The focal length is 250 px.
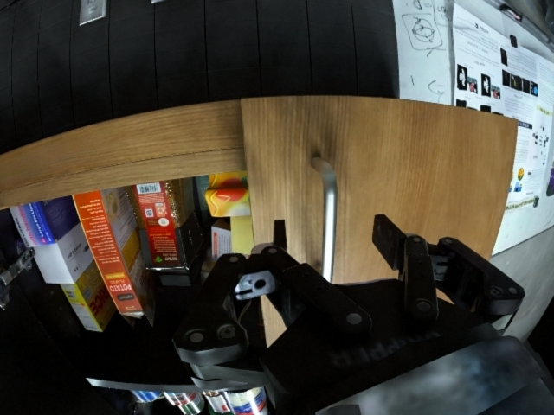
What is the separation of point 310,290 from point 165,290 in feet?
1.779

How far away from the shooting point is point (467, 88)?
639 mm

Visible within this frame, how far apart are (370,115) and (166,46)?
0.403 metres

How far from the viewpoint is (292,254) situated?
8.41 inches

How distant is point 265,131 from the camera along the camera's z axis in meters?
0.173

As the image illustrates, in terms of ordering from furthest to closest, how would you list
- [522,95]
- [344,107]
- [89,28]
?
1. [522,95]
2. [89,28]
3. [344,107]

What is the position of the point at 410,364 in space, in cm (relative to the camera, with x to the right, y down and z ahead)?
(2.4, 2.9, 3.6)

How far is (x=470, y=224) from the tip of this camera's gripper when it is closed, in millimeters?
213

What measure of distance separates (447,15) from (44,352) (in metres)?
1.271

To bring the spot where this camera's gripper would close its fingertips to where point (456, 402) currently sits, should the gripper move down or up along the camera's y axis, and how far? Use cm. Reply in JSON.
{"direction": "down", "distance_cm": 1.8}

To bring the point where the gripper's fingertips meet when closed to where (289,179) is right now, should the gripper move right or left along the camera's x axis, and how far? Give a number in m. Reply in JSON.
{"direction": "left", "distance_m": 0.026}

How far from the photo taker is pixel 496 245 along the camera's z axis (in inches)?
38.51

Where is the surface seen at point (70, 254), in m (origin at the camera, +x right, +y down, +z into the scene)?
(-0.286, 0.065, 0.267)

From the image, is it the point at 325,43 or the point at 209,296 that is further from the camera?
the point at 325,43

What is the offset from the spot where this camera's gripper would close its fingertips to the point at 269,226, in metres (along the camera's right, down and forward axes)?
(-0.041, 0.002, 0.029)

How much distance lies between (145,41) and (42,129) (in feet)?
0.975

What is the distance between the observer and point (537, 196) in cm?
93.7

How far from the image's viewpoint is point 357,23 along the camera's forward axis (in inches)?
16.07

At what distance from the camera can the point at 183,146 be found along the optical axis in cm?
19.0

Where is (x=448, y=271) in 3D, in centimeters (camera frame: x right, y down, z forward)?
(9.3, 3.4, 11.3)

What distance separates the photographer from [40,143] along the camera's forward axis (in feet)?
0.522

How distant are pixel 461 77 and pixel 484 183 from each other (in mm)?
670

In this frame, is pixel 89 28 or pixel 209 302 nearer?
pixel 209 302

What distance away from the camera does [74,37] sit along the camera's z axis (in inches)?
12.39

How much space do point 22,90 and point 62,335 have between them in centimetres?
52.3

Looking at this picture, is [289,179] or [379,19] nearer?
[289,179]

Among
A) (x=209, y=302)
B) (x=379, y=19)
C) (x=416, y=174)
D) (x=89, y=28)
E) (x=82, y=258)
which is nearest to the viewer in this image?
(x=209, y=302)
